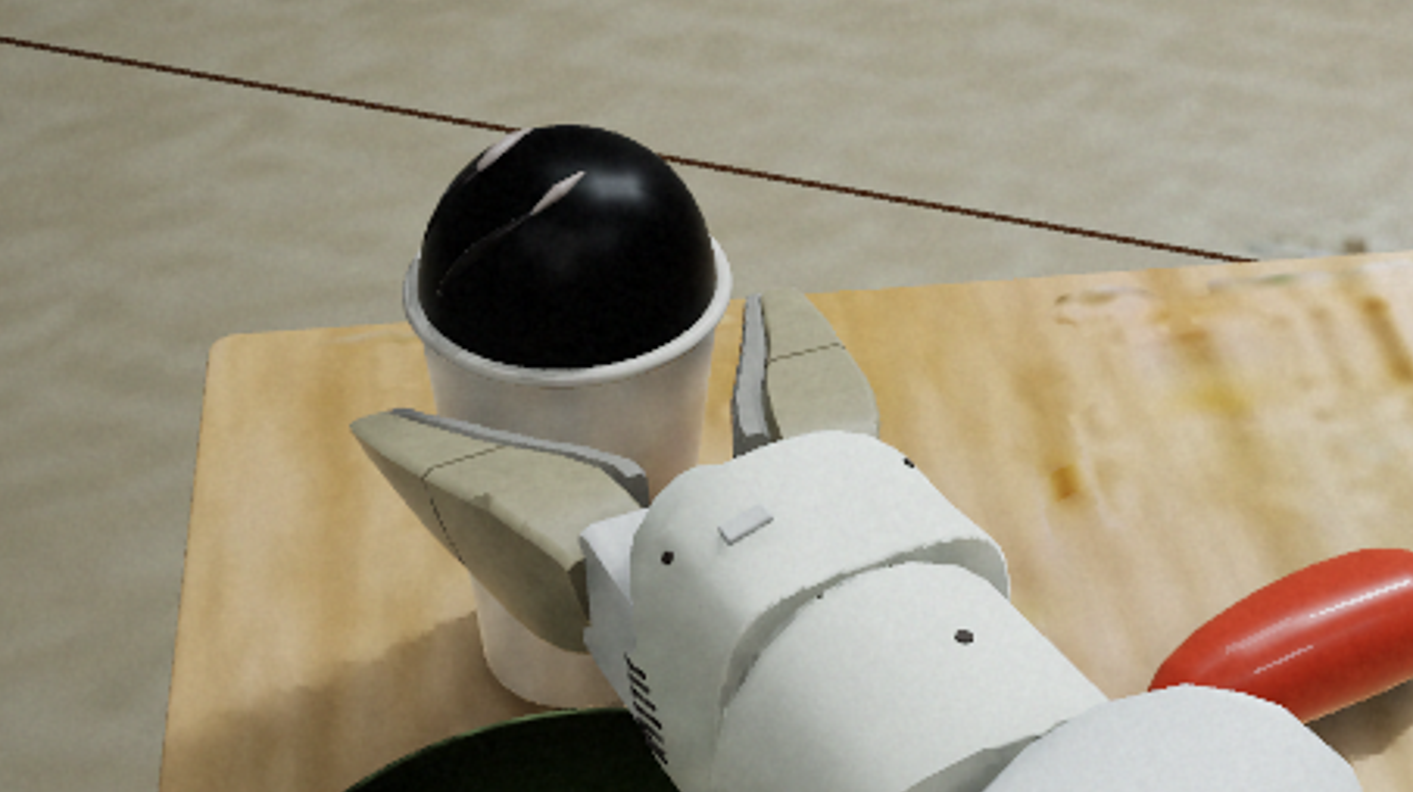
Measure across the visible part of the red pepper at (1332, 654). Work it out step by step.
True size ~ 4.5 cm
Edges: (1298, 570), (1352, 704)
Apparent size = sqrt((1352 - 1298)**2 + (704 - 570)**2) = 144 px
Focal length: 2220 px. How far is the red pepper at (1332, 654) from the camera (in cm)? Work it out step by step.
Distance = focal length * true size / apparent size = 2220 * 4.5 / 144 = 69.4 cm
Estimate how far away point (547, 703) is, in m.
0.696
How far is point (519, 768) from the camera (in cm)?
60.5
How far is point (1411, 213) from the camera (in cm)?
181.8
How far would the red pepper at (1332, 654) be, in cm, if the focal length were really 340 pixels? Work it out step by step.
Distance = focal length * true size / apparent size = 340 * 4.5 / 144 = 10.6 cm
